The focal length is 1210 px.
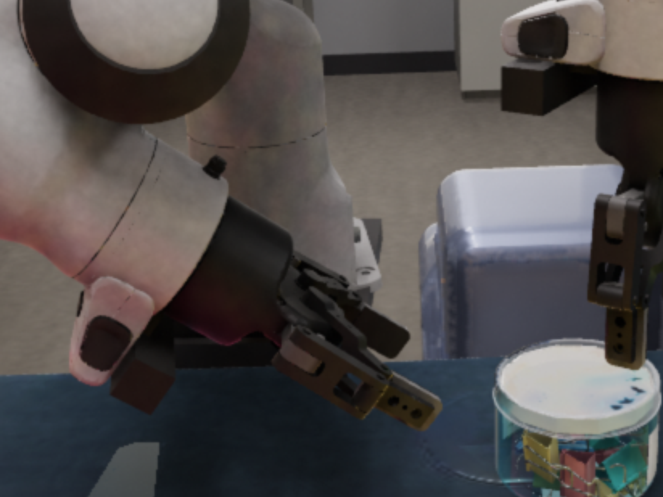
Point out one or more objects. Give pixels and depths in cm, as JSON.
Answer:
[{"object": "round clear container", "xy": [528, 468], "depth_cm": 71.8}]

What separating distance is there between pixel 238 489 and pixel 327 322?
0.155 m

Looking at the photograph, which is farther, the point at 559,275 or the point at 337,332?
the point at 559,275

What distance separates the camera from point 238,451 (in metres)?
0.811

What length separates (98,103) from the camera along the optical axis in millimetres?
548

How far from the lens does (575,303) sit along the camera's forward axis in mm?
1072

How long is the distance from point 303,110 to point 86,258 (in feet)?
1.079

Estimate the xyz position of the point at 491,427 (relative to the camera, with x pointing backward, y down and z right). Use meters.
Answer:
(-0.816, 0.121, 0.109)

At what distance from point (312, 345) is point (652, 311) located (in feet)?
1.744

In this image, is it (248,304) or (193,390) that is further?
(193,390)

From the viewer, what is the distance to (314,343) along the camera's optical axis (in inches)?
24.95

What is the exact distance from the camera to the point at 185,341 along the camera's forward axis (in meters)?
0.971

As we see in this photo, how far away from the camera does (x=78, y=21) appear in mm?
524

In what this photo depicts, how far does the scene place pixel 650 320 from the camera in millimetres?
1077

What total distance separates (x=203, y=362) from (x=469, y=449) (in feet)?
0.874

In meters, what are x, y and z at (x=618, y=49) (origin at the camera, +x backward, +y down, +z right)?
(-0.605, -0.102, 0.146)

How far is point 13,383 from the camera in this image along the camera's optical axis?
36.23 inches

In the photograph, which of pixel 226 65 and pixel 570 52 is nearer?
pixel 226 65
